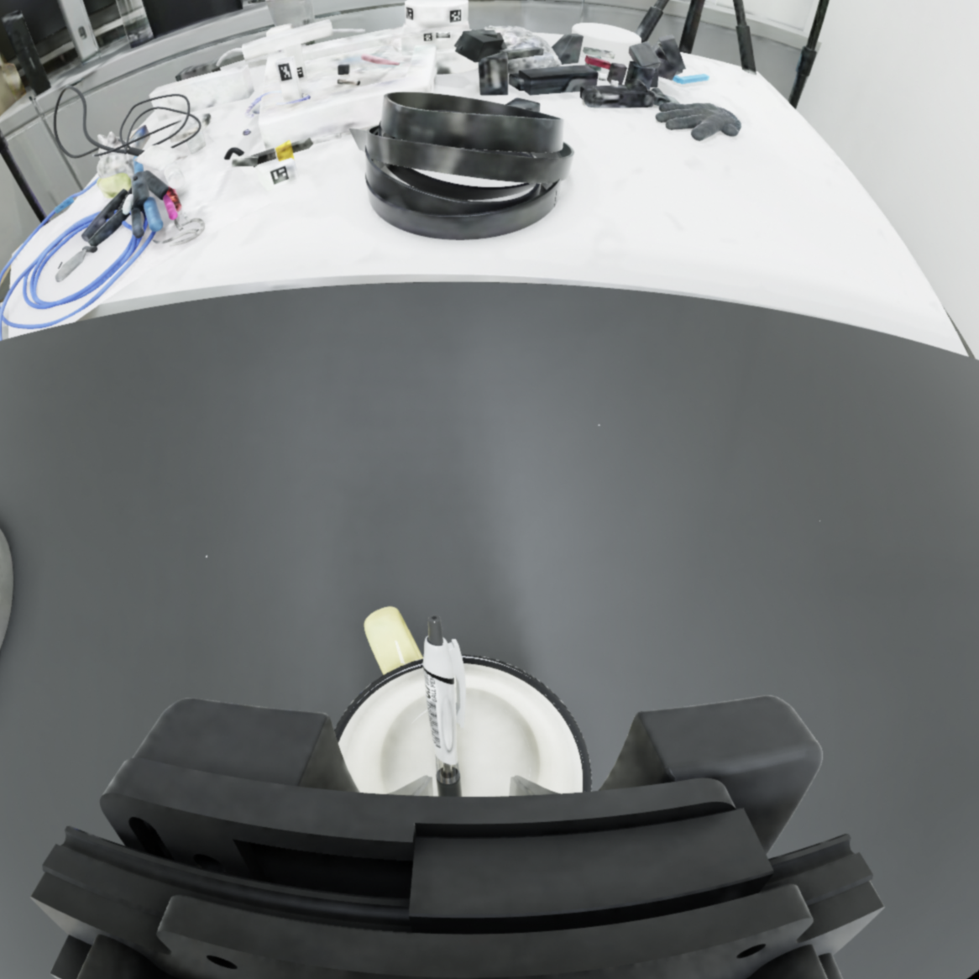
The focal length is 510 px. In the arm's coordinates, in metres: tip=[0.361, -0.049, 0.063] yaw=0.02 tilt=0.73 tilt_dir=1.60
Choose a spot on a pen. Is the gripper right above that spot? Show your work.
Pen: at (442, 664)
Where the gripper would land: (470, 757)
Offset right in the image ~ -0.009 m
Offset up in the image ~ 0.040 m
Image right, in the arm's axes = (cos(yaw), sin(yaw)) = (cos(0.02), sin(0.02)) = (1.000, 0.020)
Image up, in the arm's axes = (-sin(yaw), cos(yaw)) = (-0.020, 1.000)
Move = offset right * image right + offset up * image up = -0.009 * (1.000, 0.020) + 0.040 * (-0.020, 1.000) = (-0.010, 0.040) m
Goal = tip + move = (0.361, -0.049) + (-0.010, 0.040) = (0.351, -0.009) m
Length of the move = sqrt((-0.010)**2 + 0.040**2) = 0.041 m
Lined up (within 0.02 m)? 0.041 >= 0.02, so no
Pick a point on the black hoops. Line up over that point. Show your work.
Black hoops: at (463, 227)
Where the gripper would land: (470, 757)
Offset right in the image ~ -0.004 m
Offset up in the image ~ 0.404 m
Image right, in the arm's axes = (cos(yaw), sin(yaw)) = (cos(0.02), sin(0.02)) = (1.000, 0.020)
Image up, in the arm's axes = (-sin(yaw), cos(yaw)) = (-0.020, 1.000)
Move = offset right * image right + offset up * image up = -0.004 * (1.000, 0.020) + 0.404 * (-0.020, 1.000) = (-0.012, 0.404) m
Goal = tip + move = (0.361, -0.049) + (-0.012, 0.404) = (0.349, 0.355) m
Length of the move = sqrt((-0.012)**2 + 0.404**2) = 0.404 m
Lined up already (within 0.02 m)? 0.404 >= 0.02, so no
